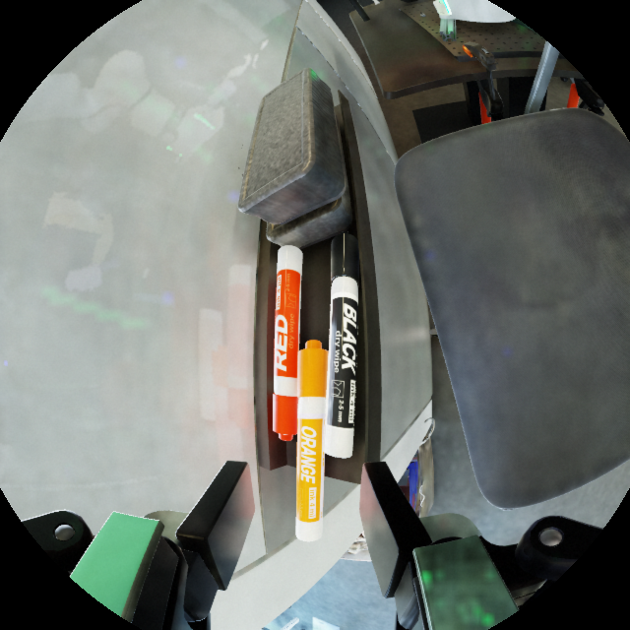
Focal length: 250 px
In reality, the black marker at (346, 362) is 14 mm wide.
